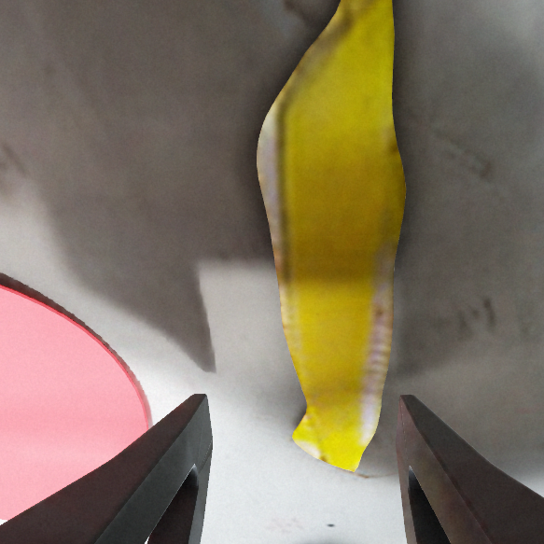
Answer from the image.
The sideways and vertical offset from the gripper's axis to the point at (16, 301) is 6.0 cm to the left and 2.2 cm up.
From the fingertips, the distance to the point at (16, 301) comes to 6.4 cm.
